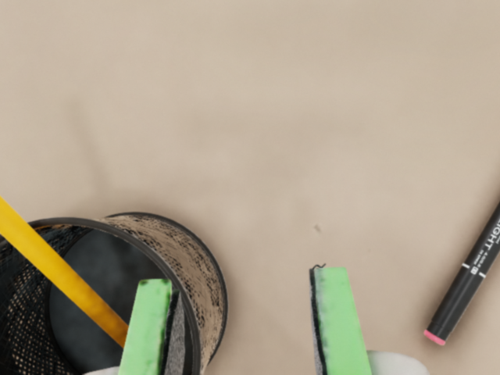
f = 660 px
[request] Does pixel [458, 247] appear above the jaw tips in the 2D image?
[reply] yes
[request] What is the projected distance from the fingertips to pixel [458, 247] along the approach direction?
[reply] approximately 116 mm
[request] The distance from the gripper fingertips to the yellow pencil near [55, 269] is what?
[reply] approximately 75 mm
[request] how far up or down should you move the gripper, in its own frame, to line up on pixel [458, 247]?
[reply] down by 59 mm
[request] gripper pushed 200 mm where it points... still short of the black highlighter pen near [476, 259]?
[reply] no
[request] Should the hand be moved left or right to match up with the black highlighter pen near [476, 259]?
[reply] right
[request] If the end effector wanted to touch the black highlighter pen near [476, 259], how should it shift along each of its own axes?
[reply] right by 98 mm, down by 58 mm and forward by 105 mm
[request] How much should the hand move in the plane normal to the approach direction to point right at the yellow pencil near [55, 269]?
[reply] left by 58 mm and down by 19 mm
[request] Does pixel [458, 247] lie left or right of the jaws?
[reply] right
